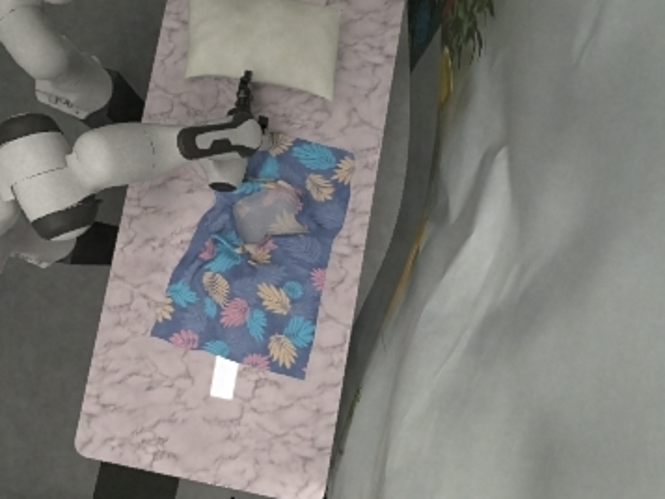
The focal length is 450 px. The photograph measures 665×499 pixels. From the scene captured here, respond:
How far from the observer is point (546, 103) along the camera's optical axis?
85.6cm

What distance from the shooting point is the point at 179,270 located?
1216 mm

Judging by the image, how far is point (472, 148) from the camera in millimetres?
1180

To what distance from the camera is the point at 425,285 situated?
3.799 ft

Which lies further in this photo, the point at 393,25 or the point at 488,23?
the point at 393,25

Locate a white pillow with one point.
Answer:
(246, 38)

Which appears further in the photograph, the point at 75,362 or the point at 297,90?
the point at 75,362

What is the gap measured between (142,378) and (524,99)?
1152 mm

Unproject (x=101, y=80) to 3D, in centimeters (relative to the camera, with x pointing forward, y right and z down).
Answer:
(116.3, -65.6, -47.3)

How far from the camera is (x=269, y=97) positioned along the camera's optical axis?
4.164 ft

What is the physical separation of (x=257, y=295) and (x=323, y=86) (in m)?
0.604

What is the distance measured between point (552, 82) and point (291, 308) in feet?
2.594

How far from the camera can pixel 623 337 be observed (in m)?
0.497

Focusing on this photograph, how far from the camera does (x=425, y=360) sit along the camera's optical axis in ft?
3.105

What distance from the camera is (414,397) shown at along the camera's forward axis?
0.906 m

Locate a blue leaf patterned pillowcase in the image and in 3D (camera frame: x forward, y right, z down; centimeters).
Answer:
(237, 265), at (123.1, -27.7, 4.5)

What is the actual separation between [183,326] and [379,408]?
56.0 cm

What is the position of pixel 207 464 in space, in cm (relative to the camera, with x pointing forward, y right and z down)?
(120.7, -35.3, 59.2)

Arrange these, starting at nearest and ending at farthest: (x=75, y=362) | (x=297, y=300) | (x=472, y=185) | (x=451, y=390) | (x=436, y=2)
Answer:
1. (x=451, y=390)
2. (x=472, y=185)
3. (x=297, y=300)
4. (x=436, y=2)
5. (x=75, y=362)
